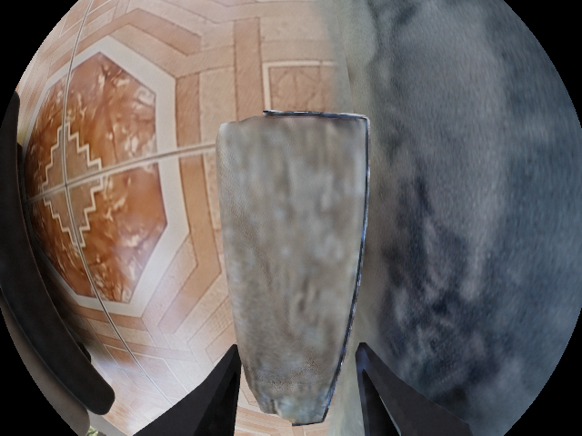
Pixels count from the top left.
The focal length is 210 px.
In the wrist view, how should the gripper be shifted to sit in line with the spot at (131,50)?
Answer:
Translate 0.158 metres to the left and 0.212 metres up.
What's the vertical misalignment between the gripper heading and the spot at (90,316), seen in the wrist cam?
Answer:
Estimate: 0.092 metres down.
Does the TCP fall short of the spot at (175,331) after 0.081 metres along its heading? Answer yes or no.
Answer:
no
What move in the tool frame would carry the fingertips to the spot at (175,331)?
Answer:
Using the gripper's own axes, the move from the fingertips to the spot at (175,331) is 0.134 metres to the left, 0.083 metres down and 0.060 metres forward.
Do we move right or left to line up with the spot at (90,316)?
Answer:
Pretty sure it's left.
